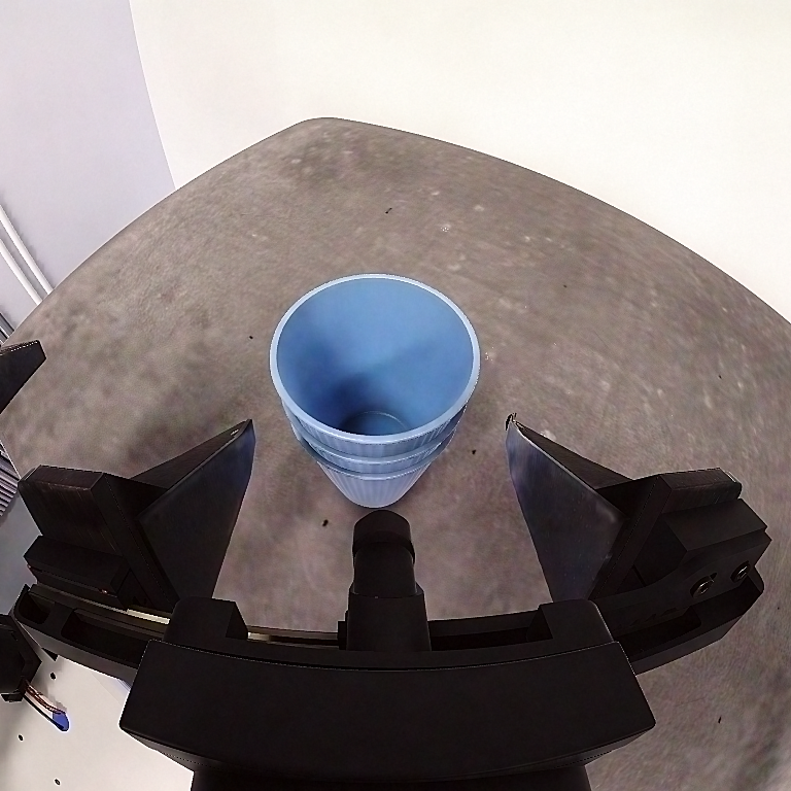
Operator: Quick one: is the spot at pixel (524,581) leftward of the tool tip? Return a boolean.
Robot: false
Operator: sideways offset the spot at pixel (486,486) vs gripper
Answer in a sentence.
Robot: The side-to-side move that centers the gripper on the spot at pixel (486,486) is 7.6 centimetres to the right.
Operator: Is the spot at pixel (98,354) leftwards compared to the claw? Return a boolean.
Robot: true
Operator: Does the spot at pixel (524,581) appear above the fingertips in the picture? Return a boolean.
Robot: False.
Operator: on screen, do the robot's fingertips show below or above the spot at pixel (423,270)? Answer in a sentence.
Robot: In the photo, the robot's fingertips are below the spot at pixel (423,270).
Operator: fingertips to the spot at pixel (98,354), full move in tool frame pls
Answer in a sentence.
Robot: The fingertips will meet the spot at pixel (98,354) after a gripper-frame move of 29.1 centimetres to the left, 2.6 centimetres down and 19.4 centimetres forward.
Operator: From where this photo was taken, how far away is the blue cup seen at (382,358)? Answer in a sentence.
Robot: The blue cup seen at (382,358) appears at a camera distance of 21.3 centimetres.
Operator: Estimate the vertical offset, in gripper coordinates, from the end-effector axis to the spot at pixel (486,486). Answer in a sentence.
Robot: The up/down move of the end effector in its own frame that lines it up with the spot at pixel (486,486) is 10.5 centimetres down.
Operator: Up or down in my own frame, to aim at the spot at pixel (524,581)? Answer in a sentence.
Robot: In my own camera frame, to point at the spot at pixel (524,581) I have to go down.
